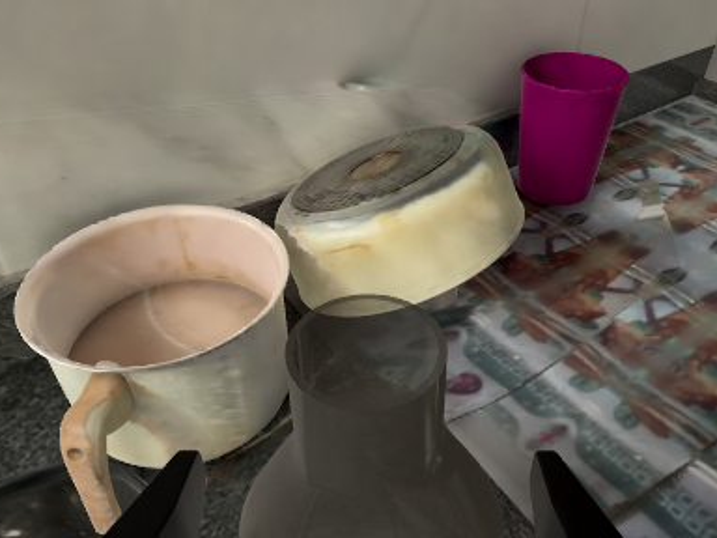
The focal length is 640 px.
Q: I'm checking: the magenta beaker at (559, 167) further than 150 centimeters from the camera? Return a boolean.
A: false
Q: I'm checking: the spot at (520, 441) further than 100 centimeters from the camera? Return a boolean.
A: false
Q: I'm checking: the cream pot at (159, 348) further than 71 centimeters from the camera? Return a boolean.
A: false
